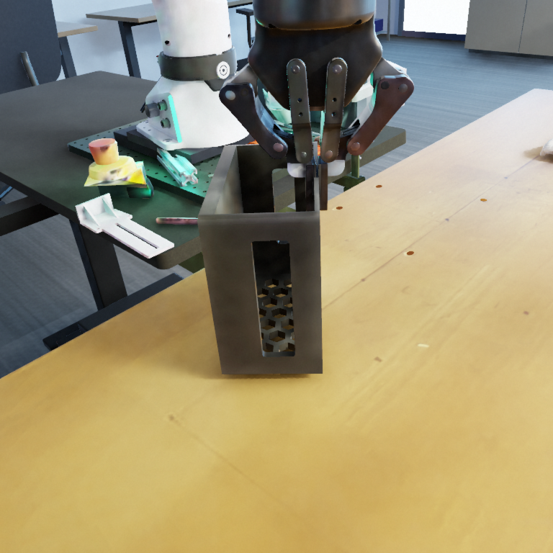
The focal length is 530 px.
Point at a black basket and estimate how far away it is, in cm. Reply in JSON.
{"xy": [235, 200], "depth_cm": 42.9}
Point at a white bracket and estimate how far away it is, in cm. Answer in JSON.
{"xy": [88, 212], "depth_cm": 75.9}
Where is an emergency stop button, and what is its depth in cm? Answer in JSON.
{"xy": [127, 181], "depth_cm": 78.2}
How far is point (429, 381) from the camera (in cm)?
39.8
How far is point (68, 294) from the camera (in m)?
2.117
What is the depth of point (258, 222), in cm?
33.2
